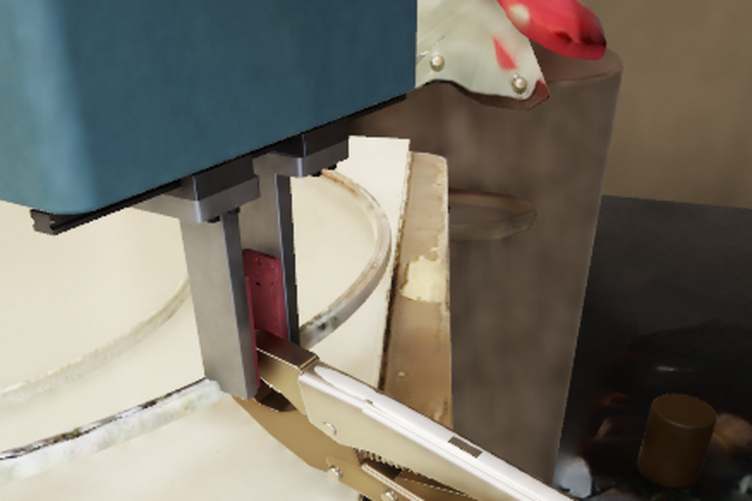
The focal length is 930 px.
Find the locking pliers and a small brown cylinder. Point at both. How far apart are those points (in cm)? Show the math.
Locking pliers: pixel (406, 457), depth: about 27.9 cm
Small brown cylinder: pixel (675, 452), depth: about 125.4 cm
Difference across the image: about 38.5 cm
Depth difference = 125.4 - 27.9 = 97.5 cm
Total distance = sqrt(difference across the image^2 + depth difference^2) = sqrt(38.5^2 + 97.5^2) = 104.8 cm
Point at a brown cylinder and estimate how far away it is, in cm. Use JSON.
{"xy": [467, 218], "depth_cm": 85.2}
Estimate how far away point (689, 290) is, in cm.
184.9
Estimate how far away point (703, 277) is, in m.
1.91
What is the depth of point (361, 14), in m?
0.27
